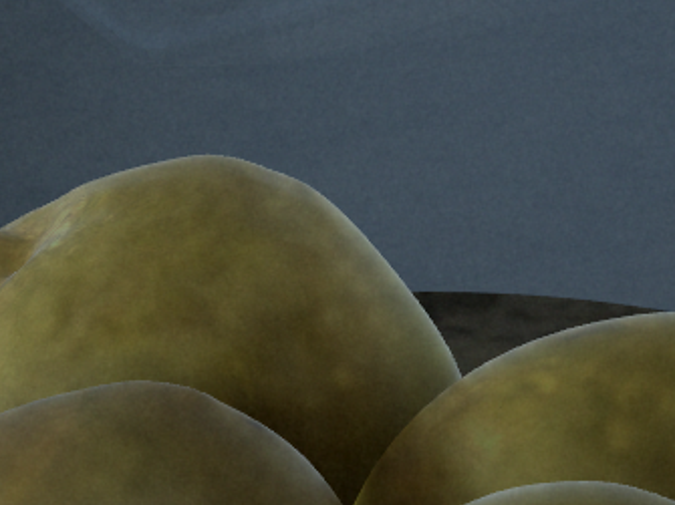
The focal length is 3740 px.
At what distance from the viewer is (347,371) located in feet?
1.311

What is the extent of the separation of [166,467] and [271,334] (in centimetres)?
4.7

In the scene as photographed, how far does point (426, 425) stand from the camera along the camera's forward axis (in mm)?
382

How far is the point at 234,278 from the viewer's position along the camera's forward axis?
39.9 centimetres

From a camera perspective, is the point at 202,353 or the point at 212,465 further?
the point at 202,353

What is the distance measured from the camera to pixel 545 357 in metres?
0.382

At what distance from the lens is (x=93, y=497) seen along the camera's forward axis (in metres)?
0.348

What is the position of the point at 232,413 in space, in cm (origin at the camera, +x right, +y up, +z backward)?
(-1.0, -1.6, -36.4)

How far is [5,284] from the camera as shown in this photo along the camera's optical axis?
0.403 m

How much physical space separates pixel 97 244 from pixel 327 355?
2.8cm

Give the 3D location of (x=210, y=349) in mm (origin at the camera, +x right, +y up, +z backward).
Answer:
(-13, -10, -393)

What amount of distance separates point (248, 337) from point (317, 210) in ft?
0.083

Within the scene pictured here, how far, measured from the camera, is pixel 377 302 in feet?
1.339

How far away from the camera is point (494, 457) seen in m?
0.372

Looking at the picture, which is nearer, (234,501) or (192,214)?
(234,501)

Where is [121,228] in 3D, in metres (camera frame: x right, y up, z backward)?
(-0.023, 0.003, -0.404)

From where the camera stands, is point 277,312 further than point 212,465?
Yes

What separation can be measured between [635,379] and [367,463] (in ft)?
0.125

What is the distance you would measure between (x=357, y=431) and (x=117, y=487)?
5.6 centimetres

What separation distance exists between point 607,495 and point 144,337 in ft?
0.257

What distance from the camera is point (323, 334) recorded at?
0.400 meters
